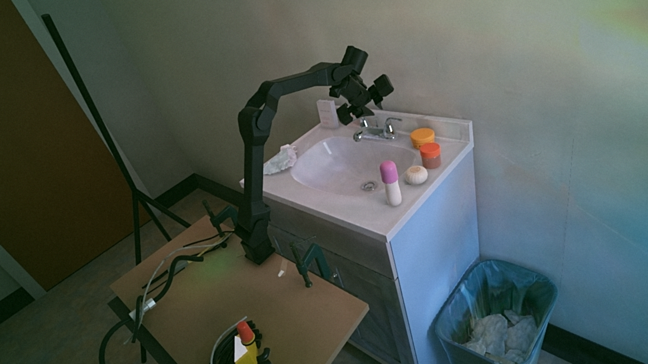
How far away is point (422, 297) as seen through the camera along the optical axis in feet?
3.806

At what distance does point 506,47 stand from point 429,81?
0.813ft

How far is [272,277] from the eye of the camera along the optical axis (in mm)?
987

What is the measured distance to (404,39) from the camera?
1.139 metres

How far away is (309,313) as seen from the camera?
86.9cm

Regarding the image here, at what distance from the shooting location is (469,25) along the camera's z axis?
0.992 m

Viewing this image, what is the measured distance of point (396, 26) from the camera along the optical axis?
1.131 metres

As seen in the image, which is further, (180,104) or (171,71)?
(180,104)

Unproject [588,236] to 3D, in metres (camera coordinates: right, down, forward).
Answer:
(0.748, 0.154, 1.102)

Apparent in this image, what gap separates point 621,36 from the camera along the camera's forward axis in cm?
79.6

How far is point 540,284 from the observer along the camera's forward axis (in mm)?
1268

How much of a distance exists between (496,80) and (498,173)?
30.0cm

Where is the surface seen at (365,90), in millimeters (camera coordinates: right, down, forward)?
(121, -264, 1126)

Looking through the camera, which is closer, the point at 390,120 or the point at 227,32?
the point at 390,120

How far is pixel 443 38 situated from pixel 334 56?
0.419 m

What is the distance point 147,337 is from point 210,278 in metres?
0.198

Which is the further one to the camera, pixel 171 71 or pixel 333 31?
pixel 171 71
